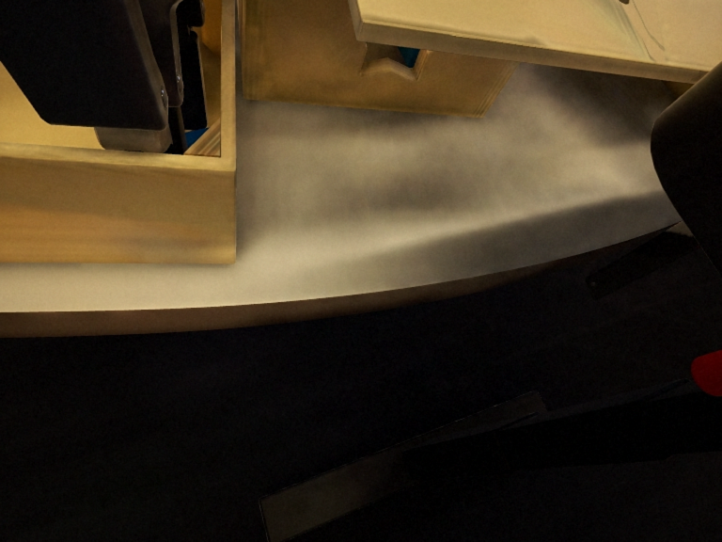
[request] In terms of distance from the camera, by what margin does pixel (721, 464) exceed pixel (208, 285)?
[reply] Relative to the camera, pixel (721, 464) is deeper than pixel (208, 285) by 91.2 cm.
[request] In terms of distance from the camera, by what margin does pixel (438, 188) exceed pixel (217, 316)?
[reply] Relative to the camera, pixel (438, 188) is deeper than pixel (217, 316) by 4.8 cm.
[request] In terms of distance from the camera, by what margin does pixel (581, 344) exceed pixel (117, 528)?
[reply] Relative to the camera, pixel (581, 344) is deeper than pixel (117, 528) by 40.6 cm.
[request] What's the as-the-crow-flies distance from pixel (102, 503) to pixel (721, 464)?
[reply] The distance separating pixel (102, 503) and pixel (721, 464) is roughly 138.2 cm.
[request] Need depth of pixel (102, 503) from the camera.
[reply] Looking through the camera, pixel (102, 503) is about 73.9 cm away.
